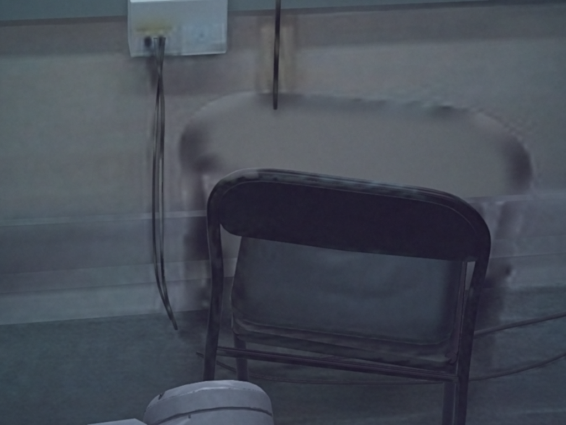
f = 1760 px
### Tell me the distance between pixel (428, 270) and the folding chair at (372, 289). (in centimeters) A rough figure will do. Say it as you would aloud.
Eleven centimetres.

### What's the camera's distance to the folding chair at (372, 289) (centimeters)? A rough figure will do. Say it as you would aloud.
Two hundred ninety-two centimetres.

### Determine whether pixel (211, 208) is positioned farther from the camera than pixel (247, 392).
Yep.

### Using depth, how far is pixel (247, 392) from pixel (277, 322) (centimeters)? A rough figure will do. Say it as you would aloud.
One hundred fifty-one centimetres.

